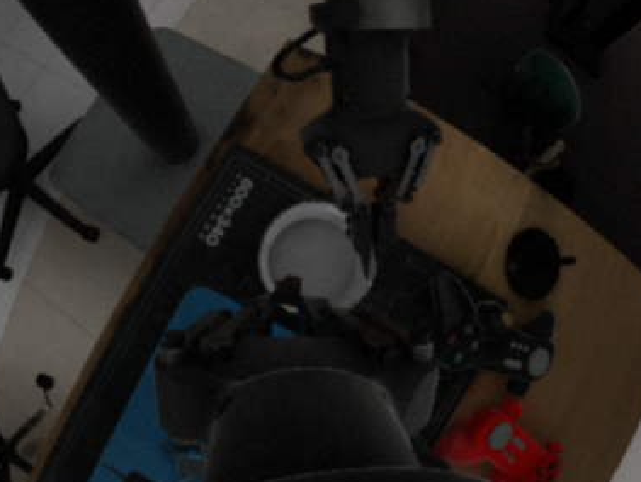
**How far is it, along the gripper's heading, from the fingertips to the round black stand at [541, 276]? Reply in plain English.**
The round black stand: 4.4 in.

**by how far is the black printed work mat at [230, 244] above or below the gripper axis in the wrist cam image
Reply in plain English.**
0.5 in up in the tool frame.

**Compute the x-y correction (gripper frame, no approach) needed to point the gripper at the black game controller. Reply in plain English.**
The offset is 7.1 in right and 2.9 in down.

**how far do I still have to push forward to be even with the black game controller
Reply in plain English.**
The black game controller: 2.5 in.

**Please tell me the depth of the black printed work mat at [230, 244] as seen from the camera. Reply in plain English.**
The depth is 14.0 in.

**How far do I shift left or right to line up with the round black stand? Reply in plain English.**
Should be 11.3 in right.

**Test item: indicate whether the black printed work mat at [230, 244] is located left or right of the gripper. Reply in plain English.**
Left for the black printed work mat at [230, 244].

